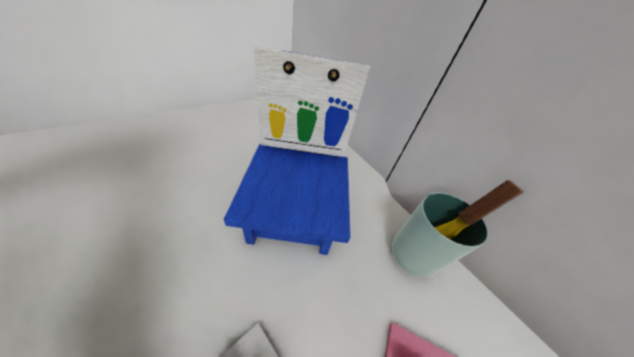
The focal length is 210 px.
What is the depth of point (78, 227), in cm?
27.4
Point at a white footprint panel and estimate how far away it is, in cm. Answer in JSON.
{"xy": [294, 107], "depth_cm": 26.9}
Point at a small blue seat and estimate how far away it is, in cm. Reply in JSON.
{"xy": [281, 176], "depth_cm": 29.8}
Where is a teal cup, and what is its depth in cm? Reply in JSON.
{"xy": [418, 247], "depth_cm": 24.2}
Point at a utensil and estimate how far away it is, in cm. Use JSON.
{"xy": [466, 218], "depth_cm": 23.8}
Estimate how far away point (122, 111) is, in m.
0.45
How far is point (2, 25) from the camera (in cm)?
30.6
